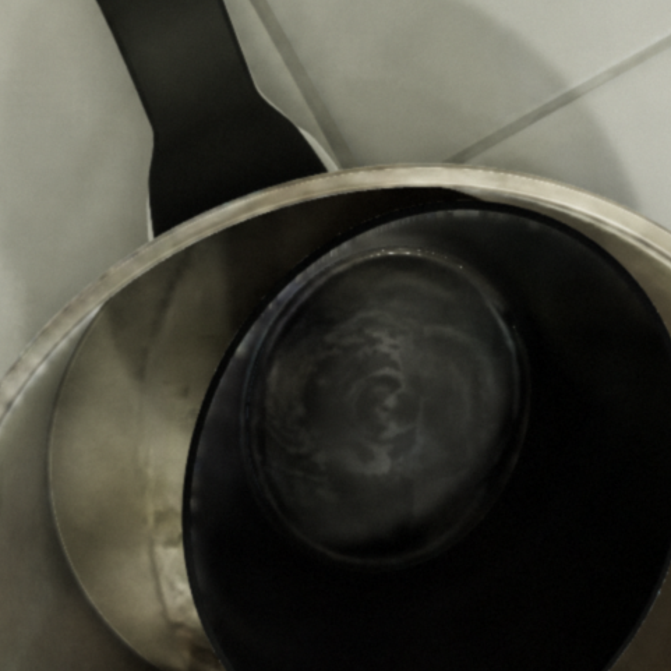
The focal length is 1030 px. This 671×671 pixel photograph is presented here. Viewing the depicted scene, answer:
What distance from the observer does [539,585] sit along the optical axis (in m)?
0.215

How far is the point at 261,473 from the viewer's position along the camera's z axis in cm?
22.5

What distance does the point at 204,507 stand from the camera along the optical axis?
7.40 inches

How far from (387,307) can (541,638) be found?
0.228 ft

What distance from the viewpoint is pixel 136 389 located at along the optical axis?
0.225 metres

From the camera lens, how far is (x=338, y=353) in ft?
0.726

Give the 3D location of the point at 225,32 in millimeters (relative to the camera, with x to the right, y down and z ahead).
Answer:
(-17, -48, 157)

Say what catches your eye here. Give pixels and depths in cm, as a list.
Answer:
- black measuring cup (408, 537): 23.4 cm

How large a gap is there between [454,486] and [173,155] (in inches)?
4.15

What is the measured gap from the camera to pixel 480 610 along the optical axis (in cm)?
21.9

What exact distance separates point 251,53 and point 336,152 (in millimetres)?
28

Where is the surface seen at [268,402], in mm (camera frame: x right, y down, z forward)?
(-15, 14, 221)

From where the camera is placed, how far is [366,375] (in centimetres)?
22.4

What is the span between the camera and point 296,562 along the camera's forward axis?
0.737 feet

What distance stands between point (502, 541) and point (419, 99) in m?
0.094
